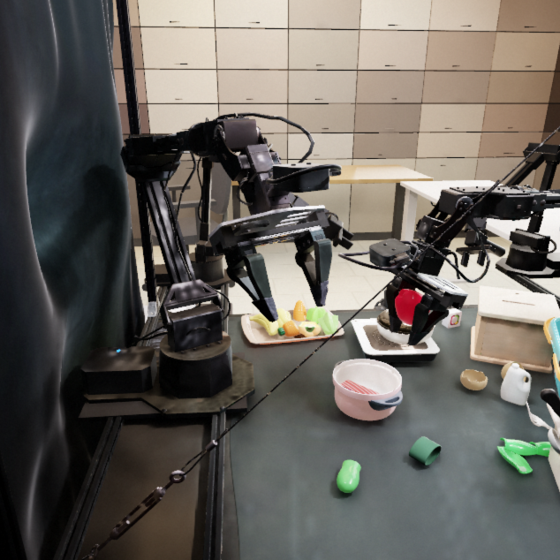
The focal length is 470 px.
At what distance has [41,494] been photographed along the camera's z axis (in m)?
0.607

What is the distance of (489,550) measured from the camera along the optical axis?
556 mm

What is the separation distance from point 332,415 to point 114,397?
0.368 meters

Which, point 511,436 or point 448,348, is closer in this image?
point 511,436

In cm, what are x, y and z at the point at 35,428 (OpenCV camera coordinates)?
(-27.0, 16.5, 52.3)

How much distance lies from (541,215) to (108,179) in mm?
1181

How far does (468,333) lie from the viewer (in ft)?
3.511

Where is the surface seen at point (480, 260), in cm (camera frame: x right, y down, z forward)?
(51.6, -5.1, 121.2)

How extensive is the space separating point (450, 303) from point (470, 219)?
127 millimetres

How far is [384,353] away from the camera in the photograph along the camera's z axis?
920 mm

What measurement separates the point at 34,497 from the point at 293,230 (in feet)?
1.483

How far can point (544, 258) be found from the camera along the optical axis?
137.1 cm

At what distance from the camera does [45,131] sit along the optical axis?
68.6cm

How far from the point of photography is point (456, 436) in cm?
74.3

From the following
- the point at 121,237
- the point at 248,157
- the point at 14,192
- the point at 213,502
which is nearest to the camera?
the point at 14,192

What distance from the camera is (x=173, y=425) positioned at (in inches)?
30.36

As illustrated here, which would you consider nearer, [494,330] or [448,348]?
[494,330]
